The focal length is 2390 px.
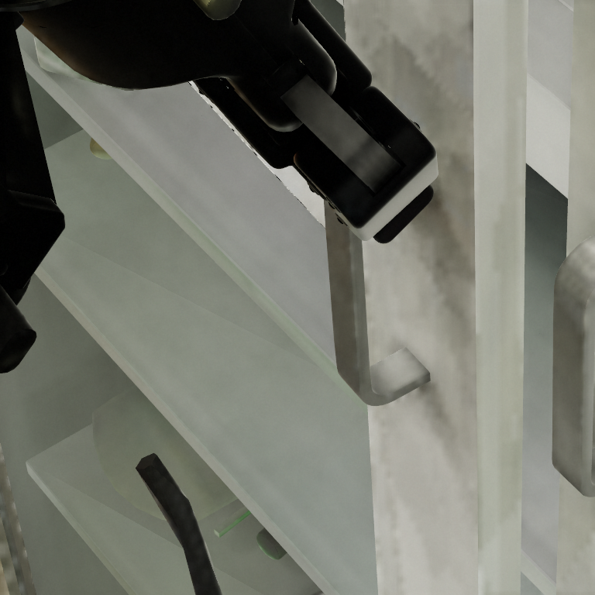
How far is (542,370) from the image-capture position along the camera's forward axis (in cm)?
98.4

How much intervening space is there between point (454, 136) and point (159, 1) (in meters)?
0.140

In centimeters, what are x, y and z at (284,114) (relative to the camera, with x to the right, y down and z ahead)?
(-0.3, -4.4, 56.9)

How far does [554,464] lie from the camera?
0.704m

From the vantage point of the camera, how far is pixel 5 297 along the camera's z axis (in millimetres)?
495

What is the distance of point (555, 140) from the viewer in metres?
0.738

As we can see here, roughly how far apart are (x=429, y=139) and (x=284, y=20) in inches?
4.52

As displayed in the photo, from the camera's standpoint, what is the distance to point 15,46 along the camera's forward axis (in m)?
0.519

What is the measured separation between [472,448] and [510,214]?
0.099 metres

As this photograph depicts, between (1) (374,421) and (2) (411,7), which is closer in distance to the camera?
(2) (411,7)

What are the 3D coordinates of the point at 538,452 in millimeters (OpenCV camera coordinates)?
(96, 62, 955)

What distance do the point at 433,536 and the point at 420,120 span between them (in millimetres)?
193

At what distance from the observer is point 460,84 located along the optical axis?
63.0cm

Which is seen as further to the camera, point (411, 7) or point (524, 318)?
point (524, 318)

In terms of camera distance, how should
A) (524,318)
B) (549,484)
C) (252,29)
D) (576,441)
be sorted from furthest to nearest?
(524,318)
(549,484)
(576,441)
(252,29)

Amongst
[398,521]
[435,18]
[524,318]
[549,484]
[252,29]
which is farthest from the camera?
[524,318]

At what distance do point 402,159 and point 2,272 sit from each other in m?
0.114

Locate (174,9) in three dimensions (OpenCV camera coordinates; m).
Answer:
(-0.027, -0.064, 0.534)

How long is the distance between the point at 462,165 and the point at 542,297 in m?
0.366

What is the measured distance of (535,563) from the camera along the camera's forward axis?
91.8 centimetres

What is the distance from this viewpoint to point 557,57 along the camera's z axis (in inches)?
29.05

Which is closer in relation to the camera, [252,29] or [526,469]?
[252,29]

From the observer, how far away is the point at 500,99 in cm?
63.3
